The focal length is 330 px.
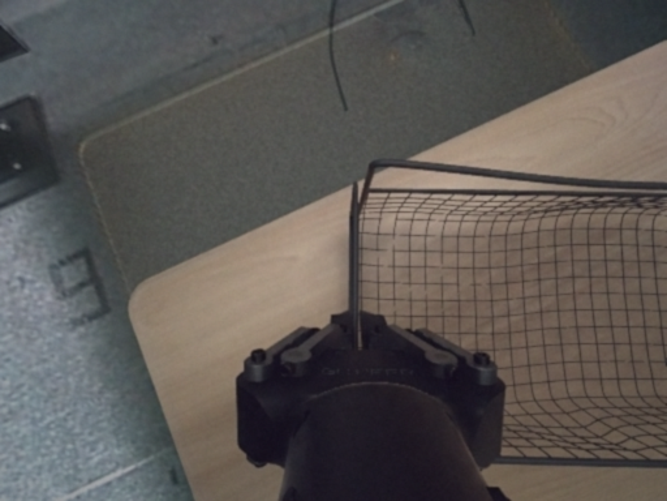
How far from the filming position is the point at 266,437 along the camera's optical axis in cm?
10.3

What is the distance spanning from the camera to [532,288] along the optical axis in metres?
0.276

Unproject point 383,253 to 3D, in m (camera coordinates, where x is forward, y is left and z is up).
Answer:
(0.284, -0.043, -0.003)

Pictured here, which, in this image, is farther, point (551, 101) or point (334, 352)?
point (551, 101)

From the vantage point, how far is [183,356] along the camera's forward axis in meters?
0.276

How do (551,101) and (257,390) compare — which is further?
(551,101)

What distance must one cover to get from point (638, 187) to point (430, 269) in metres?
0.149

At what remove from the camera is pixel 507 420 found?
26.2cm

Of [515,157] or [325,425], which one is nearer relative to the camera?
[325,425]

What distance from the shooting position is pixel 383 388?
0.085m

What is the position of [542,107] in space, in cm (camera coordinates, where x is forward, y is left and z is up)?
(29.9, -18.9, 12.9)

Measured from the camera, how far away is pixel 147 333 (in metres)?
0.279

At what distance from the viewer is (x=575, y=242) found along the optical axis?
0.921 ft

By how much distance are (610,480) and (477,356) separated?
0.257m

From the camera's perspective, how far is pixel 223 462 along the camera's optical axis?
263 mm

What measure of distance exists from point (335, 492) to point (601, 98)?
0.385 m

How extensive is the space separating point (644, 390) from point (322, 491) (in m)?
0.328
